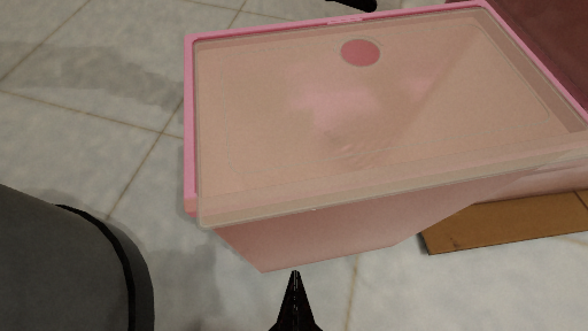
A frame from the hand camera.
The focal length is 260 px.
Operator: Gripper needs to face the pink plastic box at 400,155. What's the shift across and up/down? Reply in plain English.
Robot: Translate 4.8 cm right and 5.0 cm up.
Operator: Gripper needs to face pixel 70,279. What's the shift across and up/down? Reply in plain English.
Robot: Translate 17.3 cm left and 7.0 cm down.
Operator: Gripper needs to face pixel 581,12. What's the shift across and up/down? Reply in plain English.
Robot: Translate 21.7 cm right and 11.2 cm up.
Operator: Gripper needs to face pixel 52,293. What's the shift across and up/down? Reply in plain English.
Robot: Translate 16.9 cm left and 6.1 cm down.
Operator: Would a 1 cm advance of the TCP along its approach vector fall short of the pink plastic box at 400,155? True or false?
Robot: True.
